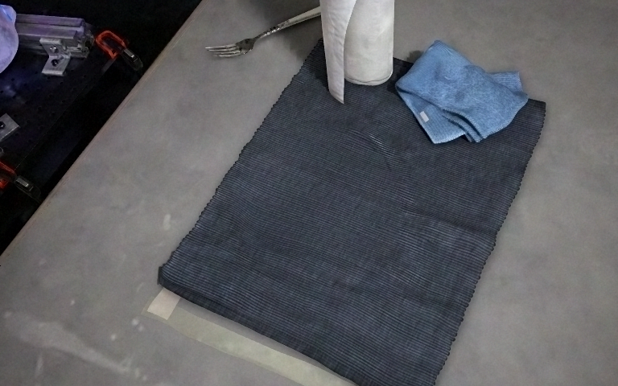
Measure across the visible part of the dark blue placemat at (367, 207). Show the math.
Real span ≈ 33.3 cm
Endpoints: (239, 153), (487, 258)
Apparent span = √((487 − 239)² + (258 − 153)²) = 269 px
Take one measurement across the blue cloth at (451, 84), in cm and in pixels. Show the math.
Real span ≈ 13.9 cm
Endpoints: (420, 55), (501, 131)
Apparent span = √((501 − 420)² + (131 − 55)²) = 111 px
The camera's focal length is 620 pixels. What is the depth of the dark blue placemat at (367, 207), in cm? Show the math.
Distance from the camera = focal length × real span / apparent span = 620 × 33.3 / 269 = 76.8 cm
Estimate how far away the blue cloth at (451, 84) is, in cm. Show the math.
Distance from the camera = focal length × real span / apparent span = 620 × 13.9 / 111 = 77.6 cm
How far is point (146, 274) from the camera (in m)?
0.73
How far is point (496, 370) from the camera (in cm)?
64.1
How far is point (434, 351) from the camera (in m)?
0.65
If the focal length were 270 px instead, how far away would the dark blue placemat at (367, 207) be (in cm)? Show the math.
Distance from the camera = focal length × real span / apparent span = 270 × 33.3 / 269 = 33.4 cm
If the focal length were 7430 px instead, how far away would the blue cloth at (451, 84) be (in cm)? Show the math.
Distance from the camera = focal length × real span / apparent span = 7430 × 13.9 / 111 = 930.4 cm
